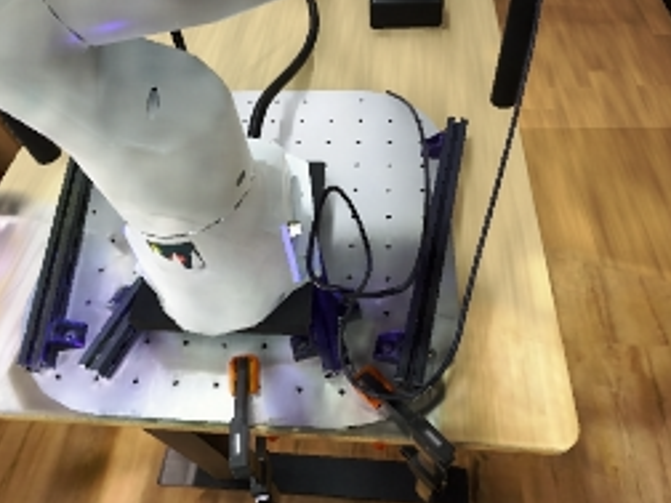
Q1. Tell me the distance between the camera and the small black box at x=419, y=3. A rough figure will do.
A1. approximately 0.7 metres

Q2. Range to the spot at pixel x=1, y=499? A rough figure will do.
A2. approximately 1.3 metres

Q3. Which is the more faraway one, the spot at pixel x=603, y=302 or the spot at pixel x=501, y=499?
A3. the spot at pixel x=603, y=302

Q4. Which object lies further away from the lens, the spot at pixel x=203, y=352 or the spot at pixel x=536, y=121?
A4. the spot at pixel x=536, y=121

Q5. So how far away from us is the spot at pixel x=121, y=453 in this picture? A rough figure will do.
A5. approximately 1.3 metres

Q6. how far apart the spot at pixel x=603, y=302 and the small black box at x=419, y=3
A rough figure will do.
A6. approximately 1.0 metres

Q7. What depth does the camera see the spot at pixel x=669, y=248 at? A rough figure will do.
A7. approximately 1.5 metres

